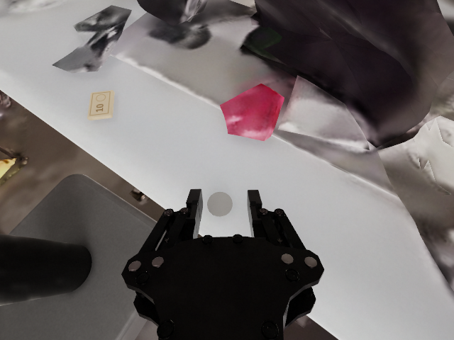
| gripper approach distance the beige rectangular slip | 0.106 metres |
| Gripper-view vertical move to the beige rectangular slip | up |
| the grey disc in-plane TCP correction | left 0.008 metres, down 0.020 metres |
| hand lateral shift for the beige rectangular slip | left 0.141 metres |
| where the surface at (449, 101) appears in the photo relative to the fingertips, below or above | above |
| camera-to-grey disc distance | 0.190 metres |
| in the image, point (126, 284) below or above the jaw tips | below |
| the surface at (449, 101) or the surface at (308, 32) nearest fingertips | the surface at (308, 32) |
